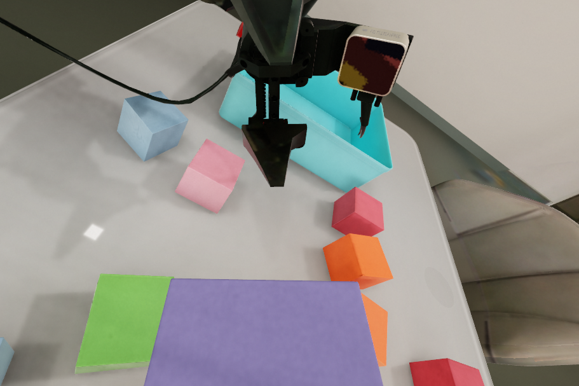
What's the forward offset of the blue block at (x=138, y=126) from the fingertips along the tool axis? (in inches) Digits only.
10.5

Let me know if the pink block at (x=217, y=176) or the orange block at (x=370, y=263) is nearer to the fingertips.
pink block

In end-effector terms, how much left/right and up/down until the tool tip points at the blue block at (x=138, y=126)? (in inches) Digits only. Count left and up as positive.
6.1, 2.0

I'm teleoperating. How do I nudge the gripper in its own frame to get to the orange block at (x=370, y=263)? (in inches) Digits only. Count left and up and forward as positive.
-5.9, -5.3, 9.8

